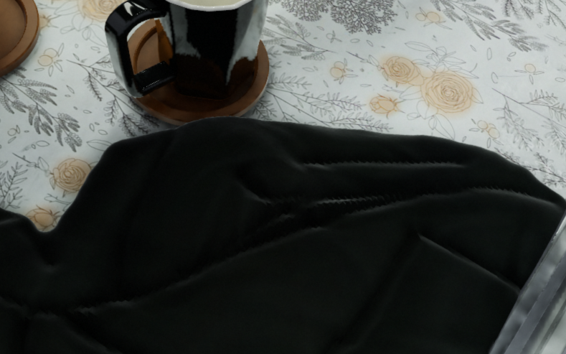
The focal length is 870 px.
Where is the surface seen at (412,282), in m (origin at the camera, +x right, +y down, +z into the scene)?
(0.081, 0.065, 0.538)

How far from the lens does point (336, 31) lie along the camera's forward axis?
69.7 cm

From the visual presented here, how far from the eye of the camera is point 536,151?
65.6 cm

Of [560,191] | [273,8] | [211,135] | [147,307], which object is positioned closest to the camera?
[147,307]

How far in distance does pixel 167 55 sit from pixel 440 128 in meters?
0.21

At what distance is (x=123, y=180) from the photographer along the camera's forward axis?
1.845ft

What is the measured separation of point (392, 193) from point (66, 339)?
9.05 inches

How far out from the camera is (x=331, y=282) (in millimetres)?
533

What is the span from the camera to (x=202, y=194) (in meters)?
0.55

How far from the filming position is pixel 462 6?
2.386 feet

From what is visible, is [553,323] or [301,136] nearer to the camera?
[301,136]

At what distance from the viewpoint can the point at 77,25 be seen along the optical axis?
0.67 metres

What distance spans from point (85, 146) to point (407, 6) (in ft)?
0.96

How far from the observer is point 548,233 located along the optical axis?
0.57 m

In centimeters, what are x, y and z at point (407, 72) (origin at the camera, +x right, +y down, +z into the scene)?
(9.9, -8.2, 68.3)

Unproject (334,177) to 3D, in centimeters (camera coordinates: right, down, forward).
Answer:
(3.4, 0.0, 57.7)

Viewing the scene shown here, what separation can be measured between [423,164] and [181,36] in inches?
7.34

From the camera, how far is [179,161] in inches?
22.36

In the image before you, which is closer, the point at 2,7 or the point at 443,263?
the point at 443,263

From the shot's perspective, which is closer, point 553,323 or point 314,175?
point 314,175

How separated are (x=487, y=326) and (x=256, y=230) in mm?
155

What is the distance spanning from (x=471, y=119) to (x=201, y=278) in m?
0.26

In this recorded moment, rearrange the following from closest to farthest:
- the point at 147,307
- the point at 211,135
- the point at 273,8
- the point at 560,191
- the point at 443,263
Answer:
1. the point at 147,307
2. the point at 443,263
3. the point at 211,135
4. the point at 560,191
5. the point at 273,8
